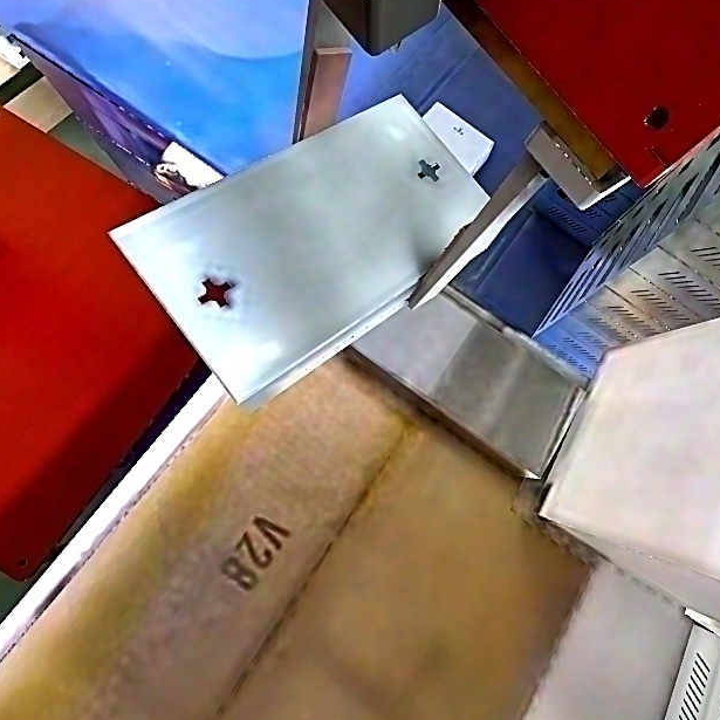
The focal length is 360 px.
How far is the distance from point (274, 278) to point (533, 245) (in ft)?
1.355

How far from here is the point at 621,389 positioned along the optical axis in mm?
234

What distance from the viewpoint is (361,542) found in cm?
25.7

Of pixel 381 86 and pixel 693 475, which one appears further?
pixel 381 86

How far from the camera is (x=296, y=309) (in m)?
0.162

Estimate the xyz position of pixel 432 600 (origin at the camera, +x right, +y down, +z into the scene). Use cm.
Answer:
(5.4, 17.4, 24.7)

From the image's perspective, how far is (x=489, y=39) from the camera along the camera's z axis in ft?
0.324

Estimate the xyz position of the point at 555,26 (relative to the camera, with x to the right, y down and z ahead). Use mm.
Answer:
(46, -77, 84)

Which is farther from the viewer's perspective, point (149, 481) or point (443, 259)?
point (149, 481)

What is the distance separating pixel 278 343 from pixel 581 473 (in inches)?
8.22

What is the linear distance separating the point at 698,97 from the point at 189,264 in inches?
6.66

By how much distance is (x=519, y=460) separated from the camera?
238 millimetres

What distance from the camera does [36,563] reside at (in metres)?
0.521

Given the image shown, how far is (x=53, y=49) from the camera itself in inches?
19.98

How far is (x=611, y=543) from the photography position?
188 mm

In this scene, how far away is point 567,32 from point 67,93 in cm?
76.6

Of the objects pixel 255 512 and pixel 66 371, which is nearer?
pixel 255 512
